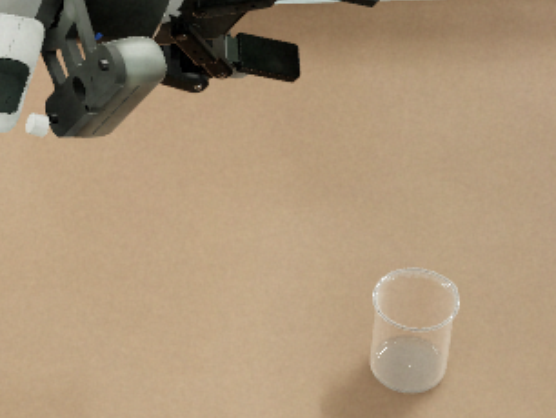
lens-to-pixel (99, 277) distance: 258 cm.
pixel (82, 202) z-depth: 262 cm.
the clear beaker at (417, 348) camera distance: 249 cm.
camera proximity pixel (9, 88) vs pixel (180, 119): Pixel (9, 88).
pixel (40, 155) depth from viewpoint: 264 cm.
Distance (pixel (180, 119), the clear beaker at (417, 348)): 26 cm.
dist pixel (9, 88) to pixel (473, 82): 49 cm.
